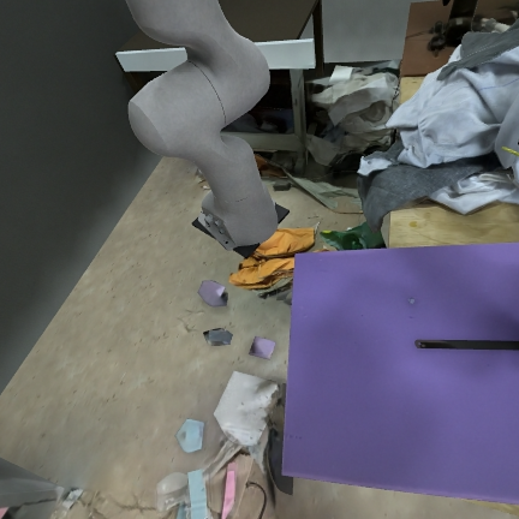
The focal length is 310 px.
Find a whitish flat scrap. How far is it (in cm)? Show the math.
Location: (244, 413)
Edges: (222, 396), (268, 418)
Apparent size = √((268 - 222)² + (418 - 396)²) = 51 px
True size ≈ 20.9 cm
Depth = focal length · true size / apparent size = 310 · 20.9 / 51 = 127.0 cm
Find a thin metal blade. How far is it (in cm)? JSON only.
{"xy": [495, 344], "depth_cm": 40.6}
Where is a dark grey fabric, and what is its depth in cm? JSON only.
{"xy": [435, 176], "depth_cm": 70.4}
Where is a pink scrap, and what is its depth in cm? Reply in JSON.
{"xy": [227, 489], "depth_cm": 108.6}
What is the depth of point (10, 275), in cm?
140.6
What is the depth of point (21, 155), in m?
1.378
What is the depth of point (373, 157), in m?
0.818
